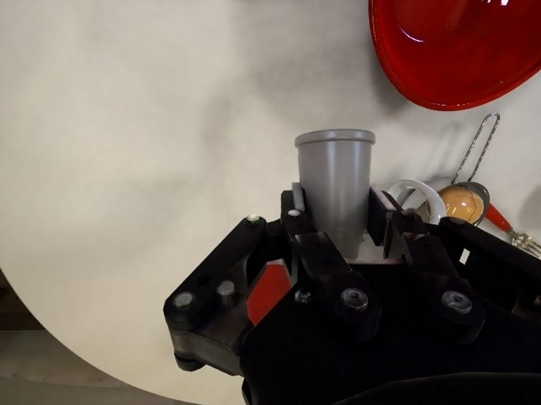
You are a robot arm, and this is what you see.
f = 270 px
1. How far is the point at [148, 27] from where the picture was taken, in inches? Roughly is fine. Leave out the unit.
7
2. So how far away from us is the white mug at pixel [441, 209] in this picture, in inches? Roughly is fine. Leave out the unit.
9
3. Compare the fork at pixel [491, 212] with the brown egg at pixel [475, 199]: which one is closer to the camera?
brown egg
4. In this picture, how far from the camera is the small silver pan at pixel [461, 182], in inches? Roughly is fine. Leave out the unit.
11
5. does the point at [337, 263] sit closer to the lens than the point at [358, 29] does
yes
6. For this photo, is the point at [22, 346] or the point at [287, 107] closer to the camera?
point at [287, 107]
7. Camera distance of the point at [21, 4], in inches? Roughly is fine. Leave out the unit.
7
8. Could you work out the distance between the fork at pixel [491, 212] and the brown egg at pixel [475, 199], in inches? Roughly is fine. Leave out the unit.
3
